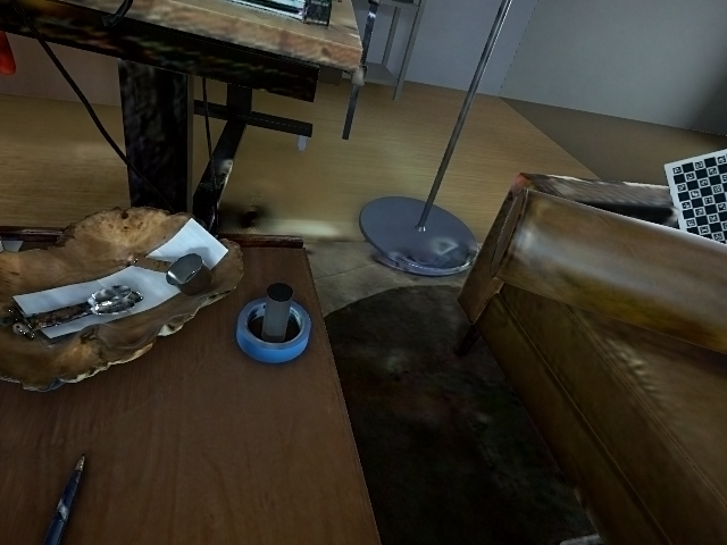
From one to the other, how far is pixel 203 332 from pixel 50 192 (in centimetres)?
112.9

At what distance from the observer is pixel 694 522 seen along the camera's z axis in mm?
603

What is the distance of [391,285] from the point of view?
1.370 m

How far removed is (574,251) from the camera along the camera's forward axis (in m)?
0.712

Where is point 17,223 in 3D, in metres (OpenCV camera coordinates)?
(-0.954, -0.136, 1.212)

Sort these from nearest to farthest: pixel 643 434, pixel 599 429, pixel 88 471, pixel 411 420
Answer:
1. pixel 88 471
2. pixel 643 434
3. pixel 599 429
4. pixel 411 420

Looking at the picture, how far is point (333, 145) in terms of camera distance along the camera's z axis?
2.074 m

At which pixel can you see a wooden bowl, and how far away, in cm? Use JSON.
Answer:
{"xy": [28, 366], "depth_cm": 43.8}

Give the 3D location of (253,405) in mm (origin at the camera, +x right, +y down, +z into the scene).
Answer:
(-125, 152, 501)

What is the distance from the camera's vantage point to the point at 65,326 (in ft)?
1.597

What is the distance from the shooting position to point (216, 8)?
617 millimetres

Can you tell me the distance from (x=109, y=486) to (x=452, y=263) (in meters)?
1.253

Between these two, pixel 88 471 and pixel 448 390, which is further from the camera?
pixel 448 390

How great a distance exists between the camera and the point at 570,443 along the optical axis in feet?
2.646

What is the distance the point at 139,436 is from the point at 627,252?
724 millimetres

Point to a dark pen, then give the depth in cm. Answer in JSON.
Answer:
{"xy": [63, 511], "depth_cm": 37.4}

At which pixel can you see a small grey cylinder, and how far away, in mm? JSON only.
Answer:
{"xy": [282, 295], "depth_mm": 530}

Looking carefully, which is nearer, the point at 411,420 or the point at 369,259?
the point at 411,420

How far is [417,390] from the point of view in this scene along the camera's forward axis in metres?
1.085

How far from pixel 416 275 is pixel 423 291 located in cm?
7.5
